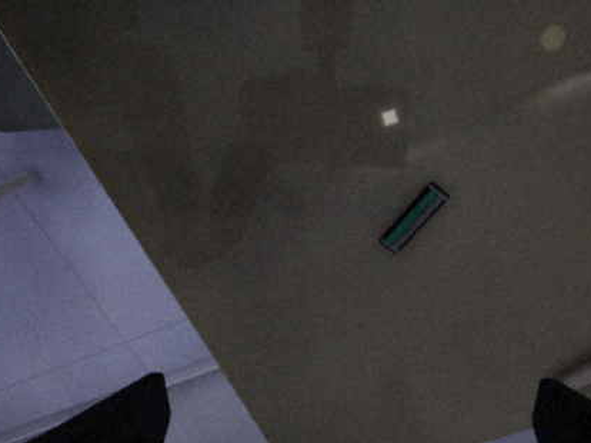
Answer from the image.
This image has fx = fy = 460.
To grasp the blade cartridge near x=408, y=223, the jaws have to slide right.
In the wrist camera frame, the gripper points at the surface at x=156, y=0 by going up.
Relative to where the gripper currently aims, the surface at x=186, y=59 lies 2.7 inches left and 2.8 inches up.
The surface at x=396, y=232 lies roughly 4.8 inches from the fingertips.
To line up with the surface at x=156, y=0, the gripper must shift left.
